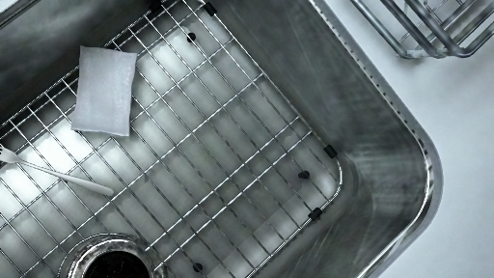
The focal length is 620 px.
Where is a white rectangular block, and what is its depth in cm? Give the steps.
Position in the image: (117, 69)
Opposite edges: (100, 133), (110, 49)
Span in the image = sqrt((110 - 100)^2 + (133 - 49)^2) = 85 px
Real span: about 10.5 cm
Distance from the camera = focal length * real span / span in the image = 620 * 10.5 / 85 = 76.6 cm
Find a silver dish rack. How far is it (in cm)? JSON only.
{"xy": [422, 40], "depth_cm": 54.6}
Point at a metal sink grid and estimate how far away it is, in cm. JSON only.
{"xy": [316, 212], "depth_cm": 82.4}
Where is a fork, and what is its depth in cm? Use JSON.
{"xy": [88, 184], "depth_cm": 76.4}
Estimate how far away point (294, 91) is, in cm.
82.5
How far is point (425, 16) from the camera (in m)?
0.506
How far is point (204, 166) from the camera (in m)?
0.830
